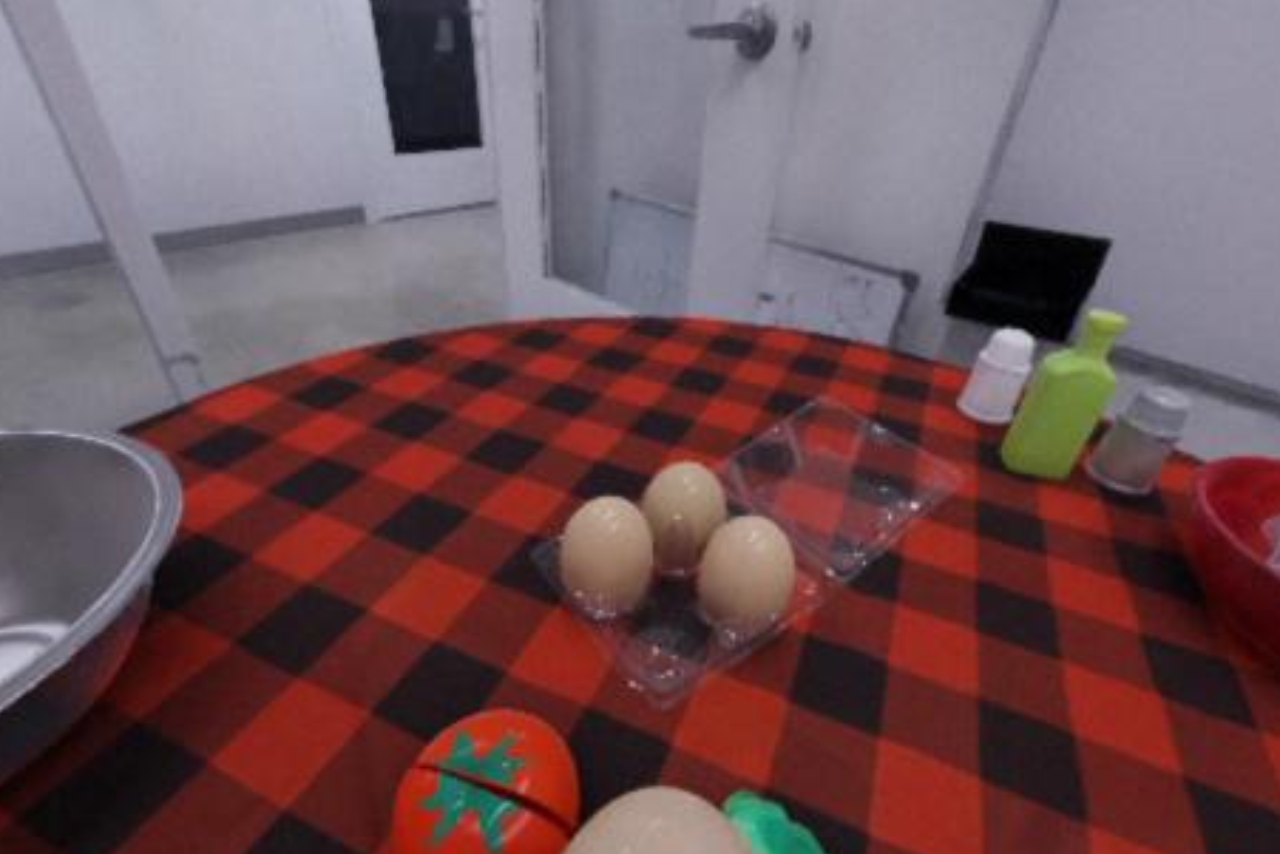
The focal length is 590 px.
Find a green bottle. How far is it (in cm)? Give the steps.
Location: (1048, 435)
Edge pixels: (1029, 473), (1110, 312)
Apparent size = √((1110 - 1029)² + (473 - 312)²) = 180 px
Actual size ≈ 11.9 cm
Depth = focal length × actual size / apparent size = 590 × 11.9 / 180 = 39.0 cm
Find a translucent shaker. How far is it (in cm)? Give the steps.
Location: (1128, 458)
Edge pixels: (1111, 487), (1168, 388)
Apparent size = √((1168 - 1111)² + (487 - 388)²) = 114 px
Actual size ≈ 7.5 cm
Depth = focal length × actual size / apparent size = 590 × 7.5 / 114 = 38.8 cm
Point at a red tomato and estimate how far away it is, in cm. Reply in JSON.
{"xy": [466, 835], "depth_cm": 18.0}
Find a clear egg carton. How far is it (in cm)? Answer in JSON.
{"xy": [850, 514], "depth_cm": 35.3}
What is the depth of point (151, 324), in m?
1.293
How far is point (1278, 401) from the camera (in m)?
0.954
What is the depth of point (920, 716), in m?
0.268
